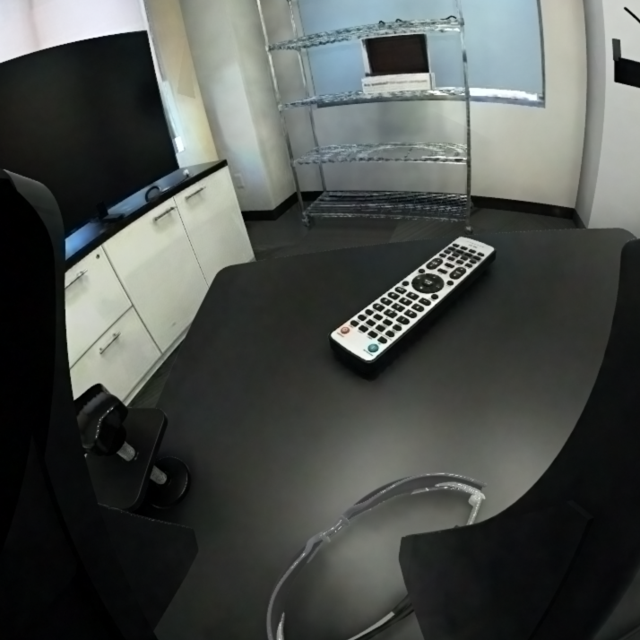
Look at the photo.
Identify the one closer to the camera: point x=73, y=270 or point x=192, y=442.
point x=192, y=442
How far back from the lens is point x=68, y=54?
833 millimetres
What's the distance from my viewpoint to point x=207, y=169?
1634 millimetres
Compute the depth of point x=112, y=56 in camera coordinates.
1033 millimetres
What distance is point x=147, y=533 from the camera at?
71 millimetres
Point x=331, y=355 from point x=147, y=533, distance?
219 millimetres
